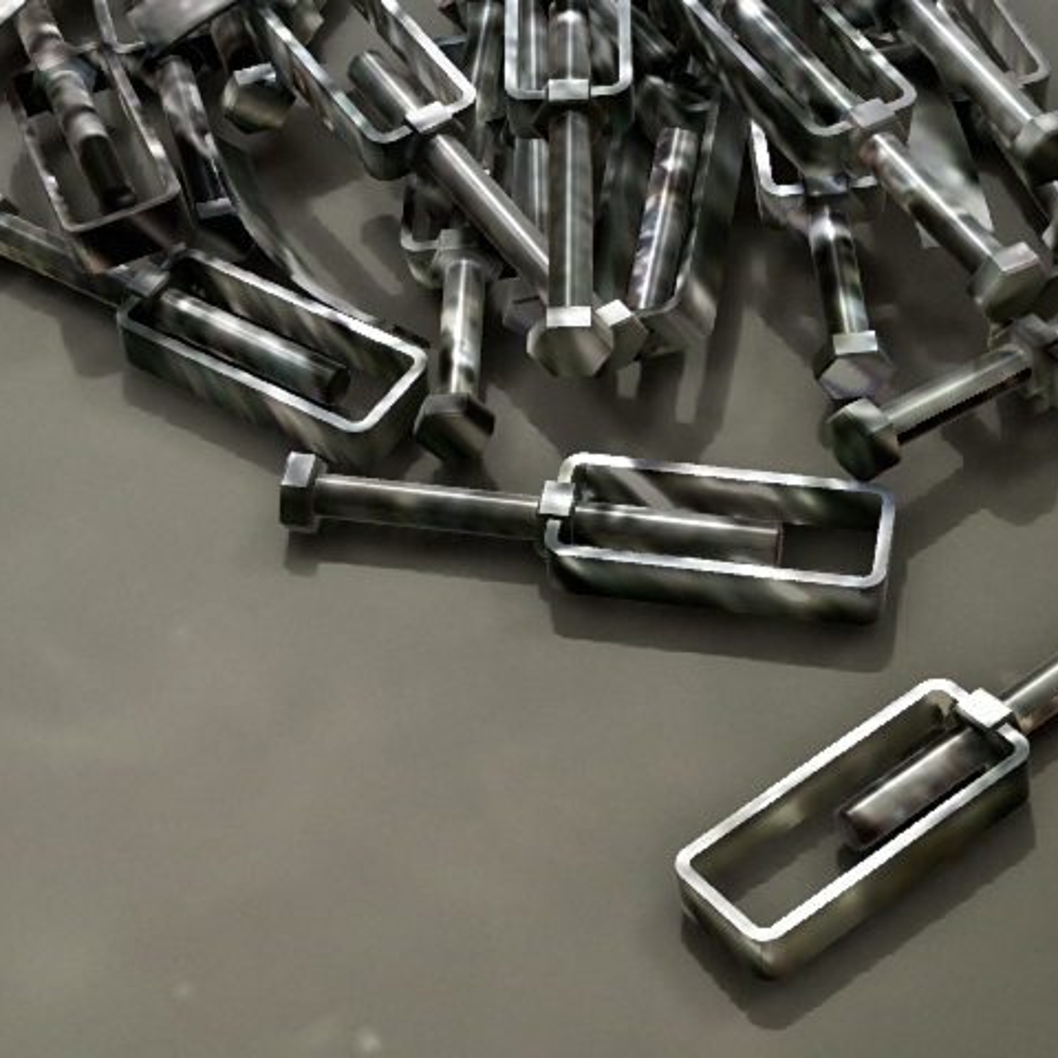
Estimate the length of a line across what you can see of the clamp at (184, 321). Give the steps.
Actual size ≈ 3.2 cm
Opposite edges: (159, 378), (213, 257)
Size in pixels = sqrt((213 - 159)^2 + (378 - 257)^2) = 133 px
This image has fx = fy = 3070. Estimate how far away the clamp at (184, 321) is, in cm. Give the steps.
Depth = focal length * actual size / size in pixels = 3070 * 3.2 / 133 = 73.9 cm
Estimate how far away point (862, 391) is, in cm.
69.1
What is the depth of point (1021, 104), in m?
0.69
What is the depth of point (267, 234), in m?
0.73
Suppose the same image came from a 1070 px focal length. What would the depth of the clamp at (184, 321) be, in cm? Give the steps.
Depth = focal length * actual size / size in pixels = 1070 * 3.2 / 133 = 25.7 cm
